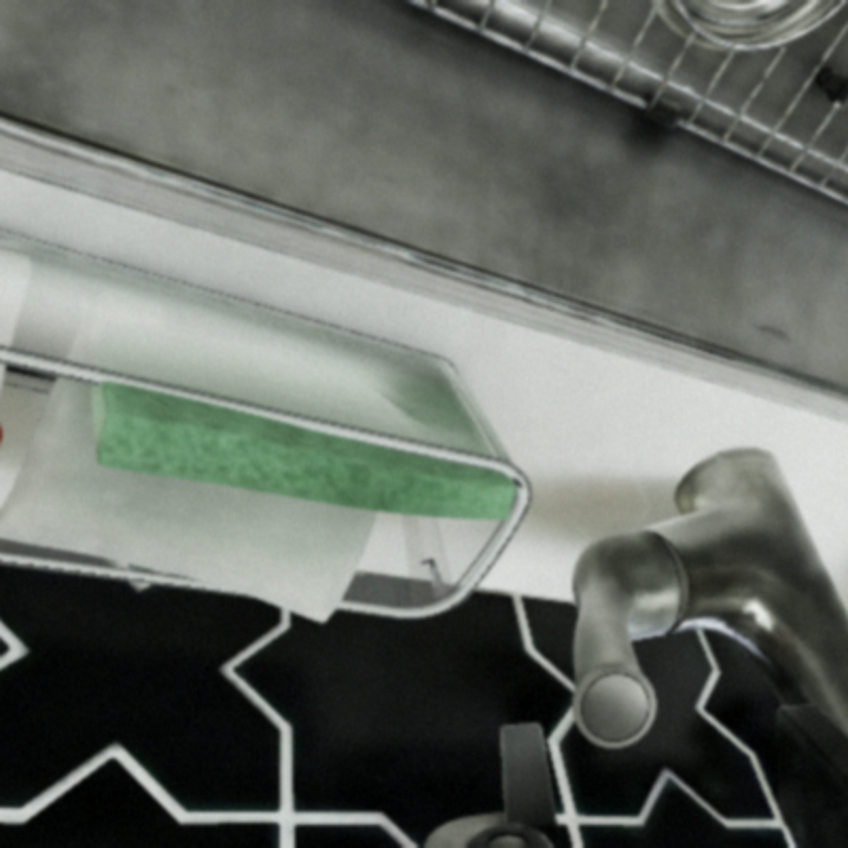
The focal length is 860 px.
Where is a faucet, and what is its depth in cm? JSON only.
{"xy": [740, 556], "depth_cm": 30.8}
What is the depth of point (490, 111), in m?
0.409
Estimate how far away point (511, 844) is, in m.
0.110
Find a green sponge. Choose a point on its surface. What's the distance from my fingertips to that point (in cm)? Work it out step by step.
Where the fingertips would meet: pixel (658, 762), depth ≈ 15.9 cm
Green sponge: pixel (155, 422), depth ≈ 19.0 cm
Ahead = object depth - fingertip depth = 19.0 - 15.9 = 3.1 cm
Right of the fingertips ≈ -10.6 cm
Down from the fingertips ≈ -6.3 cm
Straight-line distance = √(ahead² + right² + down²) = √(3.1² + (-10.6)² + (-6.3)²) = 12.7 cm
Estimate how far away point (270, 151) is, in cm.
28.9
